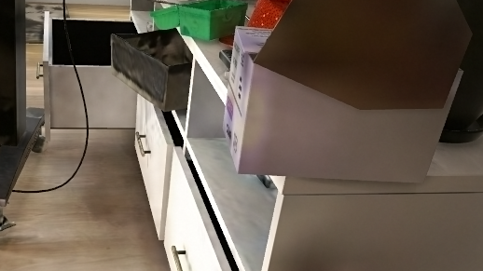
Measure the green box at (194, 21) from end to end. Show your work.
True size ~ 18.2 cm
Edge pixels: (160, 28), (245, 13)
Apparent size = sqrt((245 - 160)**2 + (28 - 13)**2) = 86 px
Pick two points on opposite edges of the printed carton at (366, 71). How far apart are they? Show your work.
True size ~ 26.2 cm
Edge pixels: (230, 65), (461, 76)
Apparent size = sqrt((461 - 230)**2 + (76 - 65)**2) = 231 px
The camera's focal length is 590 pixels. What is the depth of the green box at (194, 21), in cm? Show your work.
Depth = focal length * true size / apparent size = 590 * 18.2 / 86 = 124.9 cm
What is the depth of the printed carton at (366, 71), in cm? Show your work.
Depth = focal length * true size / apparent size = 590 * 26.2 / 231 = 66.9 cm
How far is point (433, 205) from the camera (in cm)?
77.8
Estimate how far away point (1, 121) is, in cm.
163.1
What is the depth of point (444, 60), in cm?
65.2
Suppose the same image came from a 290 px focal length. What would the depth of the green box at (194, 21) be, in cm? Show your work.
Depth = focal length * true size / apparent size = 290 * 18.2 / 86 = 61.4 cm
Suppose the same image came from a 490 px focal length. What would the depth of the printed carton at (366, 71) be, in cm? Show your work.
Depth = focal length * true size / apparent size = 490 * 26.2 / 231 = 55.6 cm
